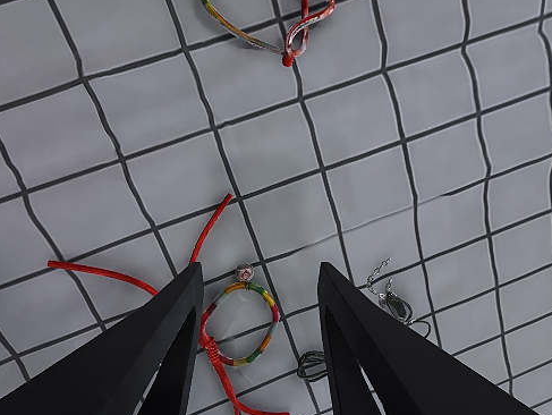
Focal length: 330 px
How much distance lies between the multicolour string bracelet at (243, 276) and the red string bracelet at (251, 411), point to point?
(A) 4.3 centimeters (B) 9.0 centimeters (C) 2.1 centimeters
B
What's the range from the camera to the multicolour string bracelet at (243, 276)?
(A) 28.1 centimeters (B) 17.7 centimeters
B
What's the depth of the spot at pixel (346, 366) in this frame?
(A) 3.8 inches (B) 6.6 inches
A
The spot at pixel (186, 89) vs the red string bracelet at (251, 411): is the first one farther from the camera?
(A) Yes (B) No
B
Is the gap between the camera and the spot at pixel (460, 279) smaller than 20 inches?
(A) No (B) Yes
B
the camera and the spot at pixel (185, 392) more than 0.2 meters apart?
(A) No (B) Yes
A
